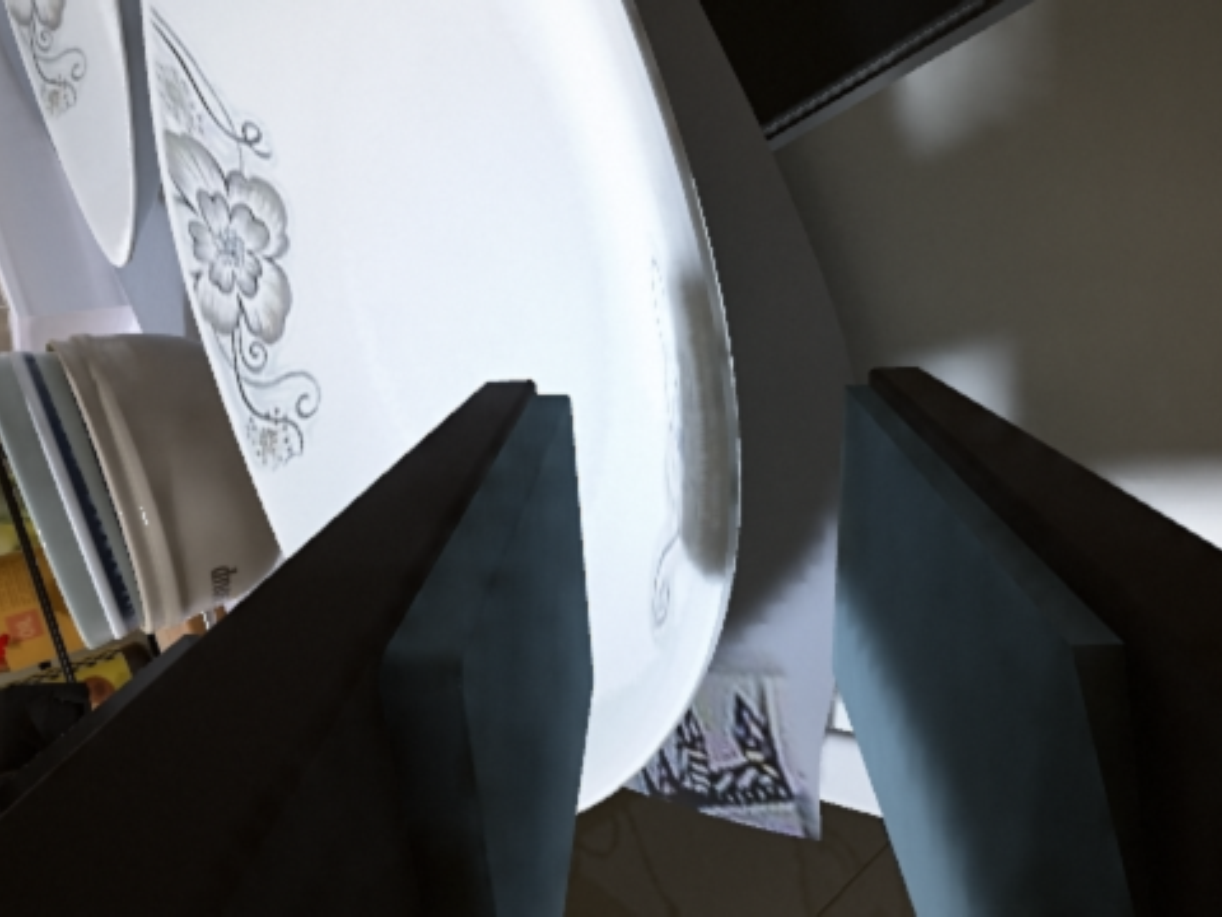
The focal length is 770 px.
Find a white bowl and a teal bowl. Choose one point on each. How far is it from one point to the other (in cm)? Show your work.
White bowl: pixel (70, 475), depth ≈ 26.4 cm
Teal bowl: pixel (3, 411), depth ≈ 26.1 cm
Offset in the image plane ≈ 2.9 cm
Depth offset = 26.4 - 26.1 = 0.3 cm
Straight-line distance = √(offset in the image plane² + depth offset²) = √(2.9² + 0.3²) = 2.9 cm
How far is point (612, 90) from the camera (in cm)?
7.8
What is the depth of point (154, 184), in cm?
27.6
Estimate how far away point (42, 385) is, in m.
0.273
